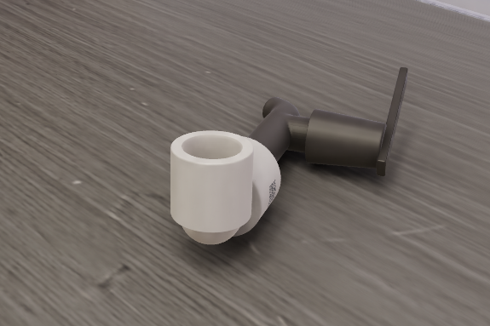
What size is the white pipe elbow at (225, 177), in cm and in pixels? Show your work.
Real size ~ 4.5 cm
Endpoints: (225, 131), (225, 240)
Apparent size = 240 - 131 = 109 px
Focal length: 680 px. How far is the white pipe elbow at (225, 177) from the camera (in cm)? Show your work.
Depth = focal length * real size / apparent size = 680 * 4.5 / 109 = 28.1 cm
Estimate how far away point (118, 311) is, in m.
0.263
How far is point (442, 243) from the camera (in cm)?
31.2
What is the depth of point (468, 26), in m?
0.575
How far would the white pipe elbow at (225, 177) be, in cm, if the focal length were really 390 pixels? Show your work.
Depth = focal length * real size / apparent size = 390 * 4.5 / 109 = 16.1 cm
